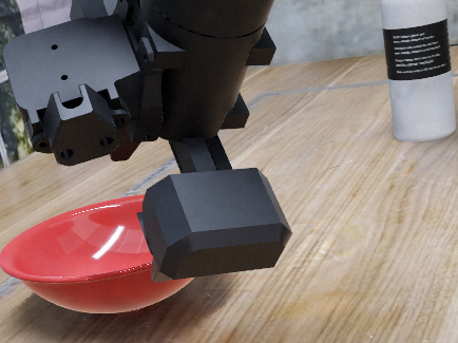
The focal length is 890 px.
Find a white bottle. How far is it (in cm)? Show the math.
Location: (407, 65)
Opposite edges: (387, 72), (451, 66)
Span in pixels = sqrt((451 - 387)**2 + (72 - 66)**2) = 64 px
Physical span ~ 6.0 cm
Distance = focal length * physical span / span in pixels = 890 * 6.0 / 64 = 83.4 cm
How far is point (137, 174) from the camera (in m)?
0.978
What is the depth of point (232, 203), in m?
0.400
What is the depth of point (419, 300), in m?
0.552
